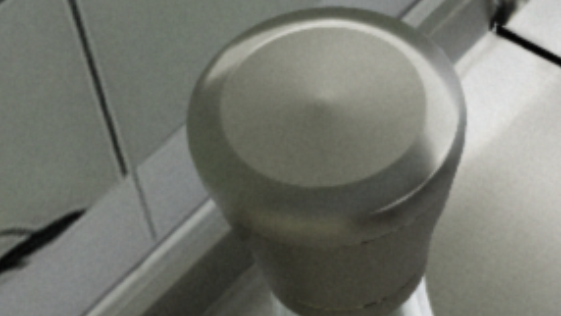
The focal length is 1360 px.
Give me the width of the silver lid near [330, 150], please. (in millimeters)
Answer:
63 mm
